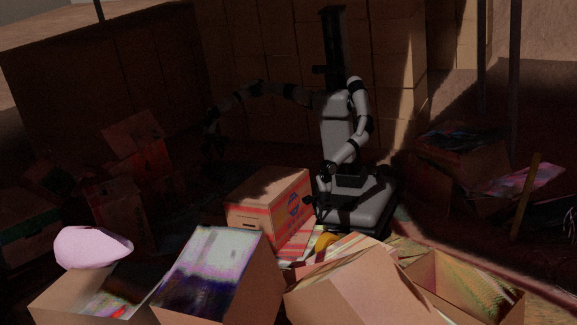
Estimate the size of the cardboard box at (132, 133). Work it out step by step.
Actual size ≈ 37.4 cm
Edge pixels: (105, 147), (157, 121)
Apparent size = √((157 - 105)² + (147 - 121)²) = 58 px
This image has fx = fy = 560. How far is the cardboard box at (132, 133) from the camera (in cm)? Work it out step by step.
Depth = focal length · actual size / apparent size = 560 · 37.4 / 58 = 361.1 cm
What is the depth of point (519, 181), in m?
2.857
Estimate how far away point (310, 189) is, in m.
3.026
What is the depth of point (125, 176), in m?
3.327
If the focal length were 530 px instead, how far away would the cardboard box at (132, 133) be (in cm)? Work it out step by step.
Depth = focal length · actual size / apparent size = 530 · 37.4 / 58 = 341.8 cm
